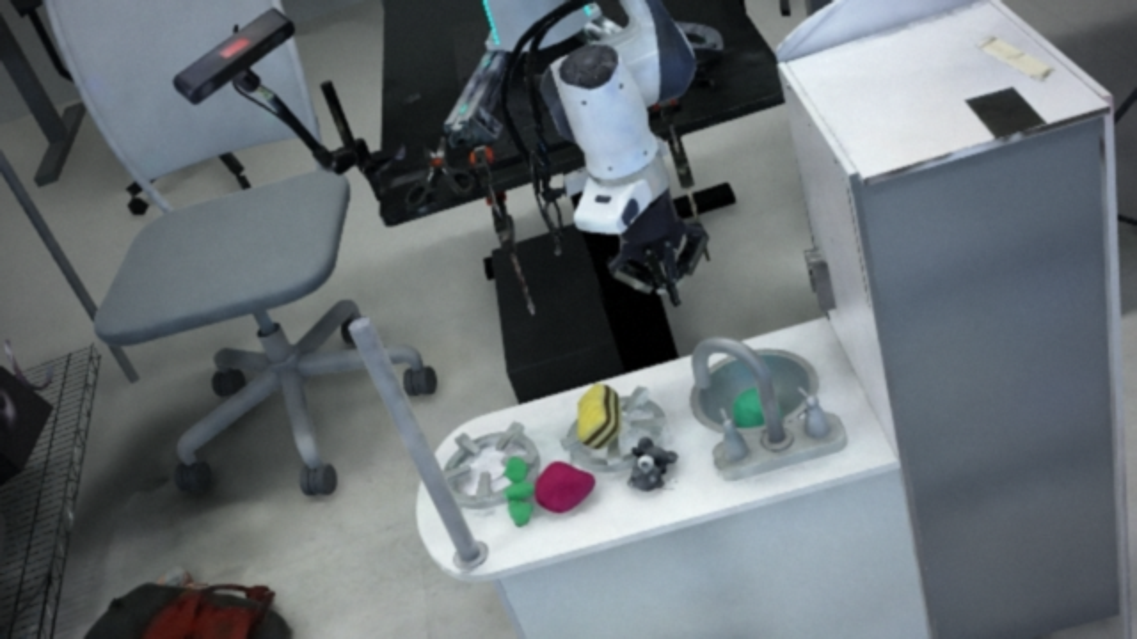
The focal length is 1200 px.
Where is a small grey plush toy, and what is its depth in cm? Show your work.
Pixel: (658, 457)
Edges: (640, 489), (657, 446)
Apparent span = √((657 − 640)² + (489 − 446)²) = 46 px
Actual span ≈ 5.7 cm
Depth = focal length × actual span / apparent span = 1200 × 5.7 / 46 = 148.7 cm
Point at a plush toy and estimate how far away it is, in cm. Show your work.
Pixel: (555, 487)
Edges: (503, 491), (591, 491)
Apparent span = 591 − 503 = 88 px
Actual span ≈ 11.1 cm
Depth = focal length × actual span / apparent span = 1200 × 11.1 / 88 = 151.4 cm
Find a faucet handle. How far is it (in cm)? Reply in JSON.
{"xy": [814, 426], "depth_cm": 140.8}
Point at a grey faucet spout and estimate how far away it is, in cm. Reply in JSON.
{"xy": [754, 357], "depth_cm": 135.8}
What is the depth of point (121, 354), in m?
2.842
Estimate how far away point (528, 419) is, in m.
1.625
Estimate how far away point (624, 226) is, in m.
1.362
